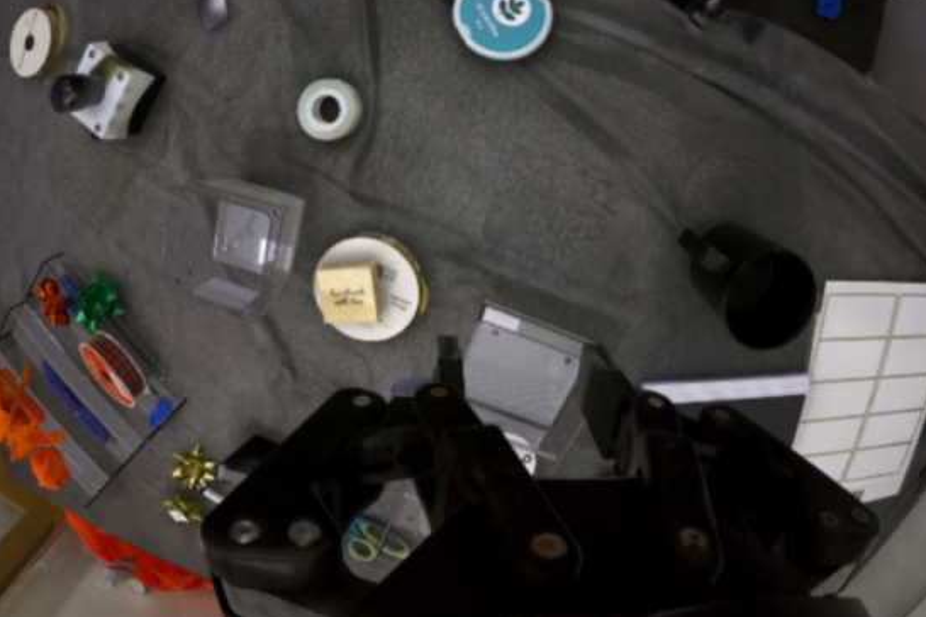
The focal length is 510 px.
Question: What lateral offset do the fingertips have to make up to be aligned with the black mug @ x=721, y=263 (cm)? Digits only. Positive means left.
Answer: -18.2

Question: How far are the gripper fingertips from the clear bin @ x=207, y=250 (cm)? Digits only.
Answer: 38.3

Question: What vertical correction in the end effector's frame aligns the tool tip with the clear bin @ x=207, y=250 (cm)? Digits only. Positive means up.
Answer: -2.3

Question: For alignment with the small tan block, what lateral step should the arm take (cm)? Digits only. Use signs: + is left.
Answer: +11.0

